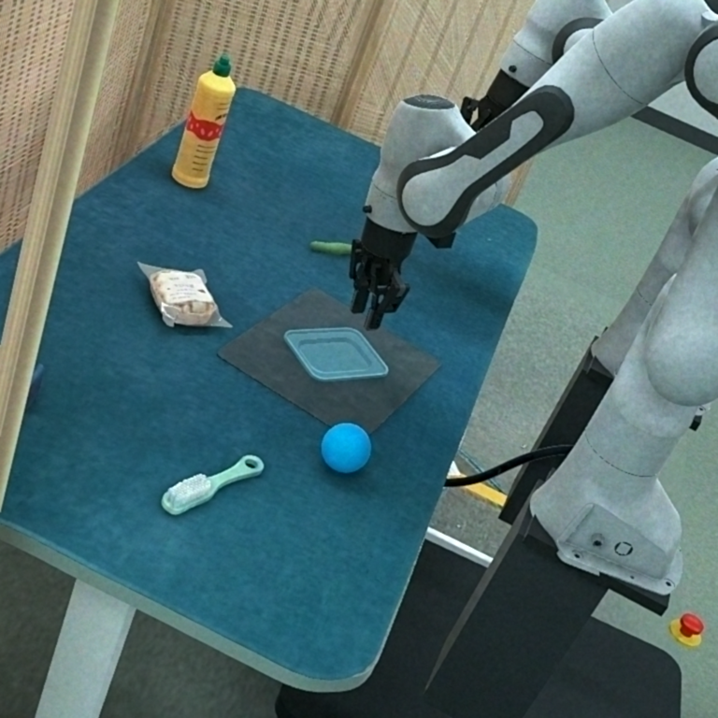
Operator: Is the yellow bottle at pixel [206, 139] more than 1m from where the picture was taken?
Robot: yes
Operator: Tell me the distance between the camera and the light green brush at pixel [175, 499]. No need to be exact.
Robot: I'd say 1.3m.
Operator: Looking at this photo, what's the depth of the blue ball at pixel [346, 440]? No need to be exact.
Robot: About 1.5m.
Operator: Which would the camera see as farther away: the point at [664, 420] or the point at [468, 332]?
Robot: The point at [468, 332] sits farther back.
Operator: How far does the point at [180, 183] lie from the point of view of this shot? No need to be exact.
Robot: I'd estimate 2.0m.
